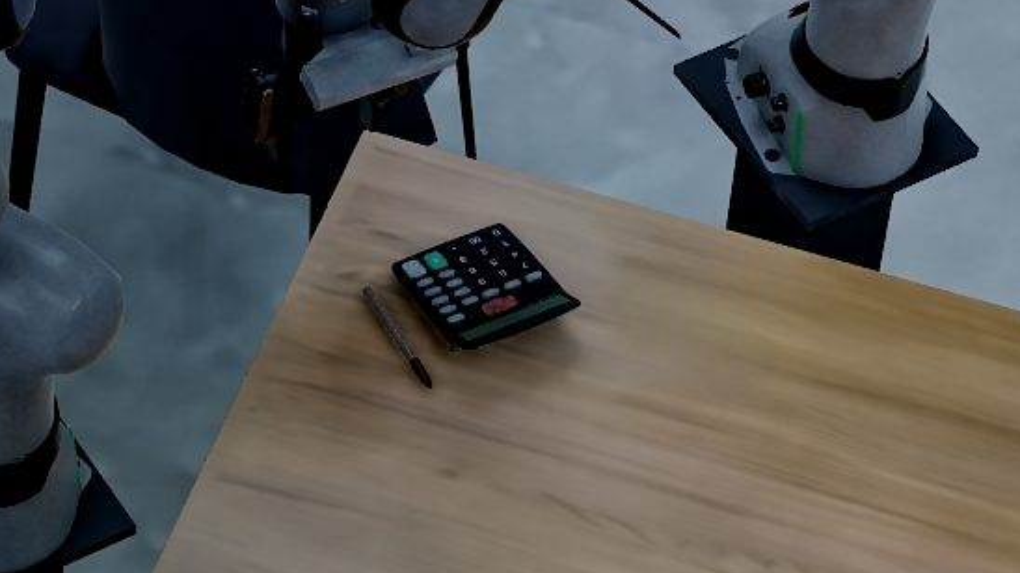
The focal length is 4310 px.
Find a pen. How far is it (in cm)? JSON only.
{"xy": [371, 296], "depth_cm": 388.6}
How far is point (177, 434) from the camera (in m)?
4.752
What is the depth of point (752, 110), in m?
4.063
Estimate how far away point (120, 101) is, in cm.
442.6
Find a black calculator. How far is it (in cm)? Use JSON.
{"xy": [462, 307], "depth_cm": 386.4}
